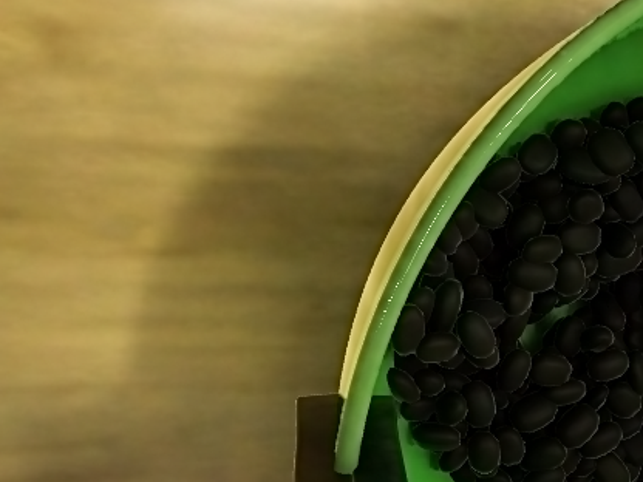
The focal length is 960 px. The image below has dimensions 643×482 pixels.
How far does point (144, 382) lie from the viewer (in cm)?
18.9

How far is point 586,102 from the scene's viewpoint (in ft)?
0.616

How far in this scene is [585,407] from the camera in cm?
20.0

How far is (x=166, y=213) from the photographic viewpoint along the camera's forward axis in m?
0.182

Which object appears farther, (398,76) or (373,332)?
(398,76)

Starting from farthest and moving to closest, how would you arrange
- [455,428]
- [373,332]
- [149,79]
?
[455,428]
[149,79]
[373,332]

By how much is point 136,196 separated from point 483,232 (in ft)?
0.224

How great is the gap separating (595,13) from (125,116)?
3.89 inches

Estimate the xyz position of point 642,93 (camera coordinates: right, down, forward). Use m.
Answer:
(0.064, -0.029, 0.190)

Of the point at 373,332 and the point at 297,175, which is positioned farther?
the point at 297,175

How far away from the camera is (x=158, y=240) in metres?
0.183

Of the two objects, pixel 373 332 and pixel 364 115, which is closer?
pixel 373 332

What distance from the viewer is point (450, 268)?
0.190m

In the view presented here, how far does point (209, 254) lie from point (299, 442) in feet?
0.205

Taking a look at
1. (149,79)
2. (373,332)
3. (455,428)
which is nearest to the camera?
(373,332)

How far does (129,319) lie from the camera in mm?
185

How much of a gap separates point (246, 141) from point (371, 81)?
0.090ft

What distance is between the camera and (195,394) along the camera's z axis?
19.3cm

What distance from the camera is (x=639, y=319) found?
206mm

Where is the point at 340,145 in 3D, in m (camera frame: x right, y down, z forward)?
(0.004, -0.019, 0.189)

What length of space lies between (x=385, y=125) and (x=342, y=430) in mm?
83

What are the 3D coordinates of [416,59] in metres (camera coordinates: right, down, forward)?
(0.019, -0.036, 0.190)

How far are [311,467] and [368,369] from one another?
0.016 m
